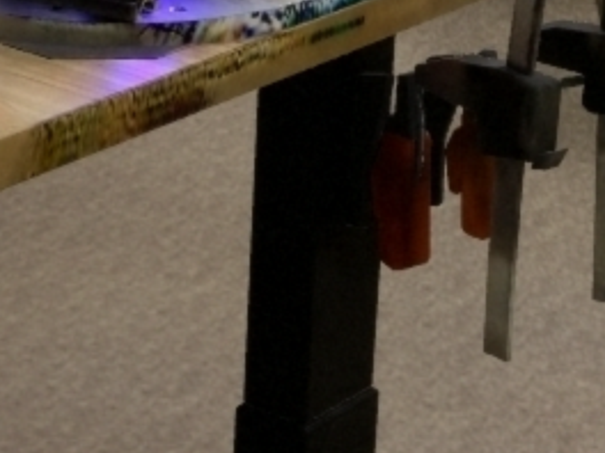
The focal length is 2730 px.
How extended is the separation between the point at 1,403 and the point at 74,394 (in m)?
0.07

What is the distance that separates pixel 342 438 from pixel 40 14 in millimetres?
385

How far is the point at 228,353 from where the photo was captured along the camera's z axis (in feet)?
8.80

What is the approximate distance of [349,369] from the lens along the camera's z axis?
1.55 meters

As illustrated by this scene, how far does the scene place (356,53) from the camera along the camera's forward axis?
1.47 metres

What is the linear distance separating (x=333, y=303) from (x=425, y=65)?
0.16 m

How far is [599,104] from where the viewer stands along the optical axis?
1.48 meters

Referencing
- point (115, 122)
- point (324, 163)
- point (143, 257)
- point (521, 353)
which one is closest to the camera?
point (115, 122)

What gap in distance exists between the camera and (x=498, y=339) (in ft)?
4.72

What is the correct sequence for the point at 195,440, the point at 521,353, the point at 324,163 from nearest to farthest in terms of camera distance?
the point at 324,163
the point at 195,440
the point at 521,353

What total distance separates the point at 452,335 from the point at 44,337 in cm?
40.5

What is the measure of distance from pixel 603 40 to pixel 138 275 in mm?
1424

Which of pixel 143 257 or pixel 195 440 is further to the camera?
pixel 143 257

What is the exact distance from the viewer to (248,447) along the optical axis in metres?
1.55

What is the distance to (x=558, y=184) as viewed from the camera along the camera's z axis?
3.12 metres

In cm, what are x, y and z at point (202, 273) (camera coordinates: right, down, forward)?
(-10.4, 4.9, 285.3)

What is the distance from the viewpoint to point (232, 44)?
129.2 centimetres

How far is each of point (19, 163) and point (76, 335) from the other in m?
1.54

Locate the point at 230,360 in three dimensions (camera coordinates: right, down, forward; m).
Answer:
(-0.070, 0.130, 2.668)

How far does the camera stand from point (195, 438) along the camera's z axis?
8.259ft

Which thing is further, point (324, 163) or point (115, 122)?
point (324, 163)

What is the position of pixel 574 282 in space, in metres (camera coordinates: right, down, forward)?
(0.286, 0.059, 2.873)

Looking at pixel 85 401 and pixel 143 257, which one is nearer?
pixel 85 401
